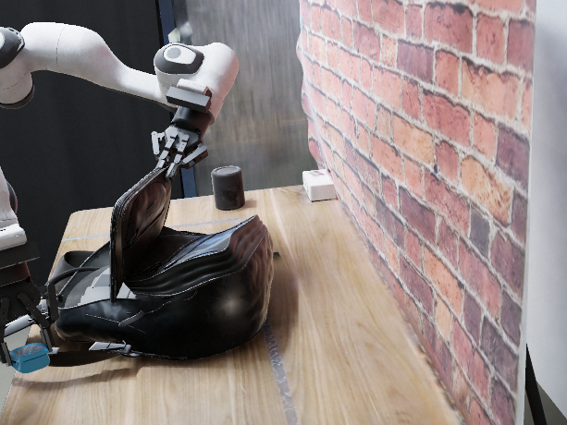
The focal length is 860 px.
- nearer item, the spot at pixel (314, 172) vs the black backpack at pixel (203, 307): black backpack at pixel (203, 307)
- Euclidean the black backpack at pixel (203, 307)–the dark cylinder at pixel (223, 187) (meters): 0.79
- distance from camera to the spot at pixel (450, 169) (meters): 1.36
- which nearer the spot at pixel (474, 161) vs the dark cylinder at pixel (223, 187): spot at pixel (474, 161)
- the small white box at pixel (317, 190) camera distance (meters): 2.32
- closer to viewer the spot at pixel (92, 39) vs the spot at pixel (276, 337): spot at pixel (276, 337)
- foreground pick, the spot at pixel (384, 189) vs the spot at pixel (502, 225): spot at pixel (502, 225)
